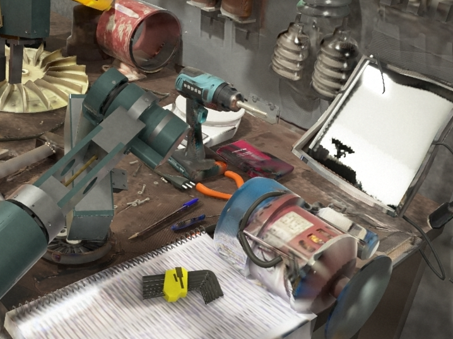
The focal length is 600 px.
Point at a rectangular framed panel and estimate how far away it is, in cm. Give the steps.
Position in the image: (394, 144)
Edges: (342, 189), (411, 71)
Size in the image = √((411 − 342)² + (189 − 71)²) = 137 px
Real size ≈ 22.5 cm
Distance from the camera = focal length × real size ÷ size in the image = 600 × 22.5 ÷ 137 = 98.5 cm
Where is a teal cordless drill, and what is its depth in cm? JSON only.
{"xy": [215, 91], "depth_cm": 92.7}
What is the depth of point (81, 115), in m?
0.587
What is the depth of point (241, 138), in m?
1.165
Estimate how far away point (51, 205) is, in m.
0.449
